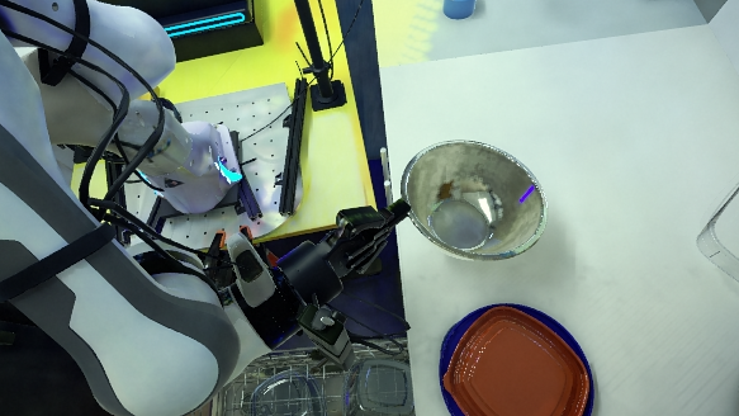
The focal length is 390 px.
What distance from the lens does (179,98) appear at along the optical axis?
1012 millimetres

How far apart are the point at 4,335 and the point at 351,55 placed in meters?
1.78

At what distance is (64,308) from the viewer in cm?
23.6

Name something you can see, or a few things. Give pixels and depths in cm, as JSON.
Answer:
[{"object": "red lid", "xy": [521, 364], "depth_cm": 51.4}, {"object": "steel bowl", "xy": [483, 199], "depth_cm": 60.0}]

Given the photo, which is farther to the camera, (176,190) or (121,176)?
(176,190)

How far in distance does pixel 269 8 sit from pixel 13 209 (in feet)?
3.54

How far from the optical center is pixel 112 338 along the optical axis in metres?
0.25

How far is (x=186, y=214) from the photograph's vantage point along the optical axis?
854mm

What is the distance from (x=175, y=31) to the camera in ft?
3.20

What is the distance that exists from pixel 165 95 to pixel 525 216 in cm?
94.5

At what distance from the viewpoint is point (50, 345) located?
39.81 inches

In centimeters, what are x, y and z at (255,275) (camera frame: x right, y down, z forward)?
(-11.9, 7.0, 40.2)

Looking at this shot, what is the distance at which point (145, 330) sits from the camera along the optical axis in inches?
10.20

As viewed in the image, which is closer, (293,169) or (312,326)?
(312,326)

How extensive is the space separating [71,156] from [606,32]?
5.420ft

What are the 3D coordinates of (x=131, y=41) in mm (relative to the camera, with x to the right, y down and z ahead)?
(-313, -218, 506)

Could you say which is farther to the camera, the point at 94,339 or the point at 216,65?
the point at 216,65

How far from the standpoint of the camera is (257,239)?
83.0cm
